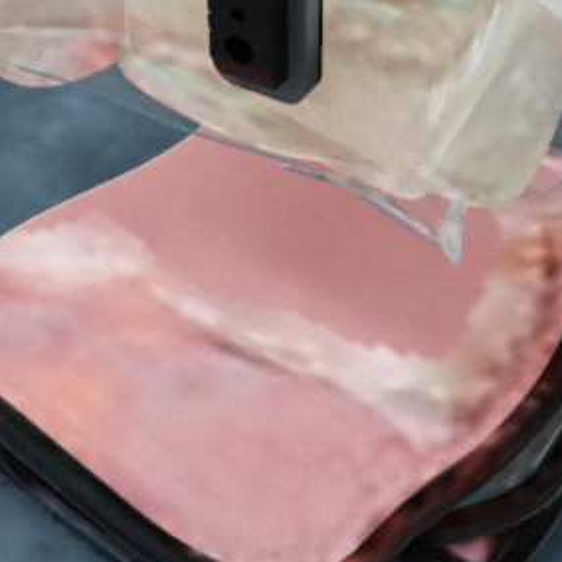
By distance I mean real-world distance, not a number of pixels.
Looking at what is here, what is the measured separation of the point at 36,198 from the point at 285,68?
153 millimetres

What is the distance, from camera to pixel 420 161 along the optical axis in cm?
30.5

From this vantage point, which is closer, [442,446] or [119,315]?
[442,446]

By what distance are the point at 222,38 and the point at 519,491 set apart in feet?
0.386

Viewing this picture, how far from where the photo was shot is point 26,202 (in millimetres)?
431

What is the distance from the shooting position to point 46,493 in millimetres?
333

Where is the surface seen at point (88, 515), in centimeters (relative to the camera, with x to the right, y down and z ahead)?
(-4.2, 5.1, 32.8)

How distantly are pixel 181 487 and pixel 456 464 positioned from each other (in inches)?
2.47

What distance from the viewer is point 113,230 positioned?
0.381 metres

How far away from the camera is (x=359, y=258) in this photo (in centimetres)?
37.4

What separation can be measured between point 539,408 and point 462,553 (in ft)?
0.121

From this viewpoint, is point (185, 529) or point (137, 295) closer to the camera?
point (185, 529)

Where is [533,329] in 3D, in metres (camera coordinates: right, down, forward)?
(0.060, 0.012, 0.355)

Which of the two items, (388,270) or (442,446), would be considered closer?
(442,446)

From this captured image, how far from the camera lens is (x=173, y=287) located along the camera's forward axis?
0.365 meters

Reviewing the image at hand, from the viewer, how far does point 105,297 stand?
362mm

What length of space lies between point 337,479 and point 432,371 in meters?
0.040

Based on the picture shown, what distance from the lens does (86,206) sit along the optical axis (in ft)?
1.274

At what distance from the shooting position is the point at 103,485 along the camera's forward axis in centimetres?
31.6

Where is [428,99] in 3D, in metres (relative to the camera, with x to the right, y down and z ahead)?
(0.029, -0.035, 0.293)
